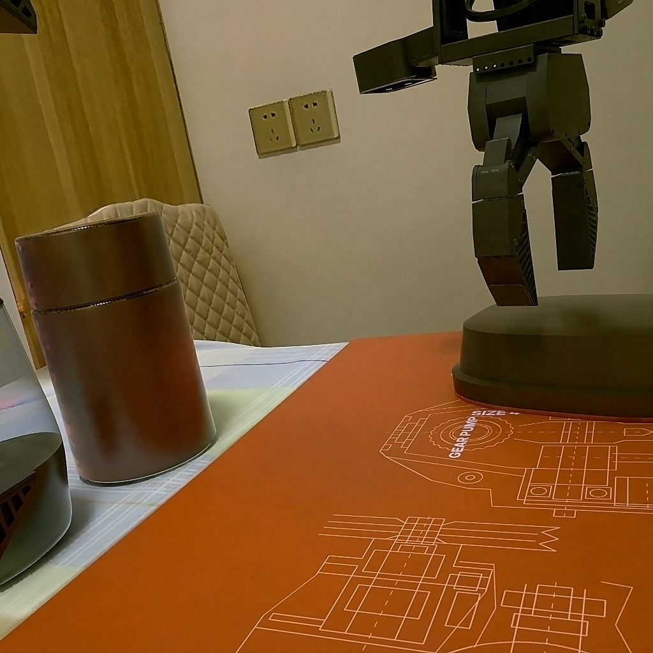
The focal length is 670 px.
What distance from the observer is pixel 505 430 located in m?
0.45

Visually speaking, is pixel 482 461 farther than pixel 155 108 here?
No

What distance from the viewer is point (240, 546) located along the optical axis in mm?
365

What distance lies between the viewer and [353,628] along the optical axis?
0.932ft

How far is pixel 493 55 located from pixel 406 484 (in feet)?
0.91

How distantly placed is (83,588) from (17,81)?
779 millimetres

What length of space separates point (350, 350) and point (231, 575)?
38.7 centimetres

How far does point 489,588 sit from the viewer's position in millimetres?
293

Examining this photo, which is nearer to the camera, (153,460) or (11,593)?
(11,593)

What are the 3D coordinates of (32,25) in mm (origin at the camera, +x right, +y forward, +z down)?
(-70, 161, -72)

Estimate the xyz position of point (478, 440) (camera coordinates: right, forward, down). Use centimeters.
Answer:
(9.9, 43.8, 7.4)

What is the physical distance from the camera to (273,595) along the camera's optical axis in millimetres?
316

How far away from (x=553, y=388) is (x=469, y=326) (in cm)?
8.2

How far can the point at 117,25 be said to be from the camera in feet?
3.63

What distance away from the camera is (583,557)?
0.30m

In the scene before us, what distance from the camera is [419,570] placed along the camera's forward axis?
12.39 inches

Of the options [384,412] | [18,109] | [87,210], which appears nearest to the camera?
[384,412]
